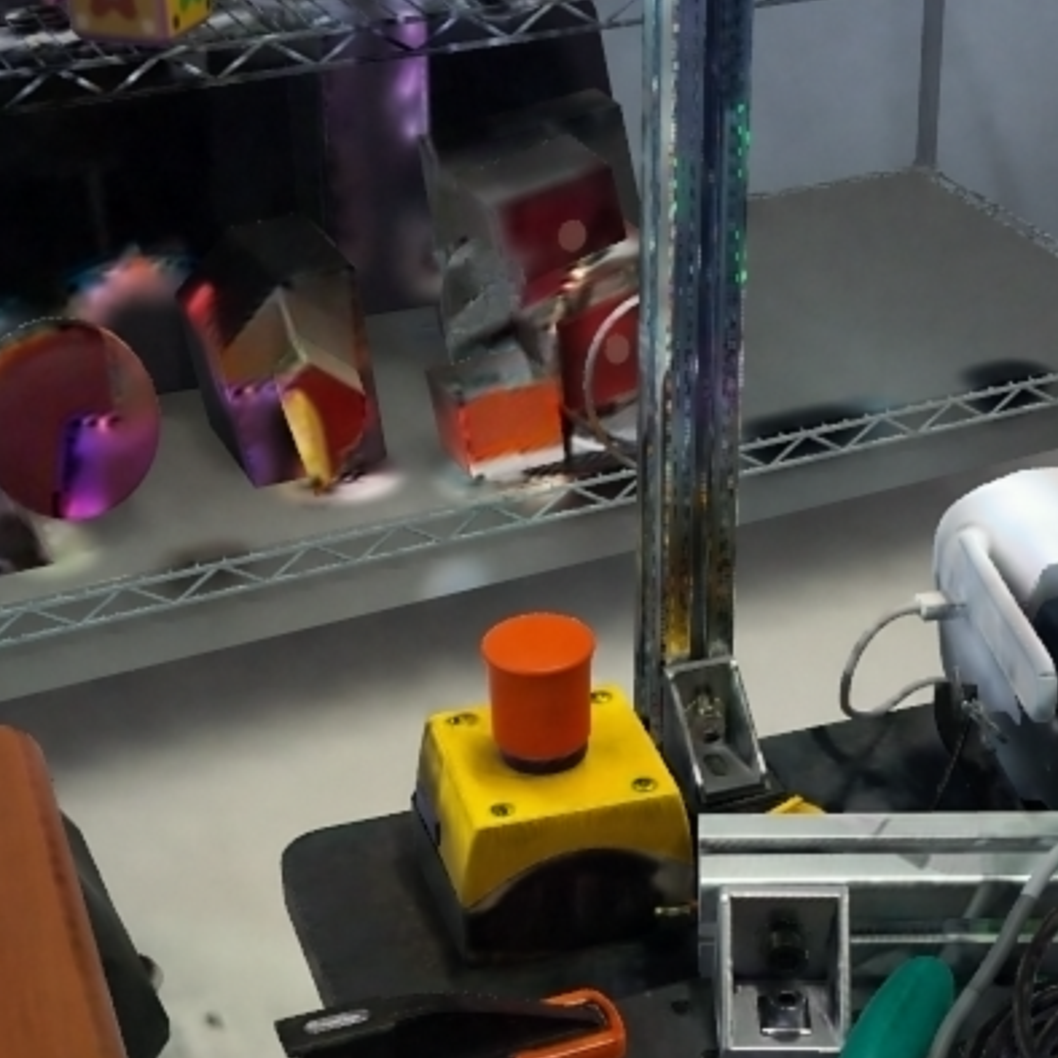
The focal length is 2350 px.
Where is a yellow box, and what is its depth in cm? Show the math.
Pixel: (589, 839)
Opposite edges: (504, 623), (576, 950)
Apparent span = √((576 - 504)² + (950 - 623)²) = 335 px
Actual span ≈ 11.3 cm
Distance from the camera = focal length · actual span / apparent span = 2350 · 11.3 / 335 = 79.3 cm
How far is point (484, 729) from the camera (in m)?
0.805
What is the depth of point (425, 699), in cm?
220.9
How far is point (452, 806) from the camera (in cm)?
77.8
